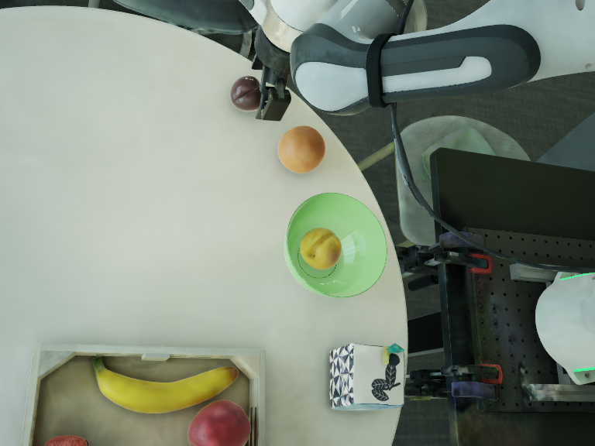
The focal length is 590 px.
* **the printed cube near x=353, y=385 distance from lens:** 781 millimeters
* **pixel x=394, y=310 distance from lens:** 925 millimeters
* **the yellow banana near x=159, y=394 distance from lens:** 734 millimeters
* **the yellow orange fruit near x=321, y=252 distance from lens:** 848 millimeters
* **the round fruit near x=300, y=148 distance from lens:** 879 millimeters
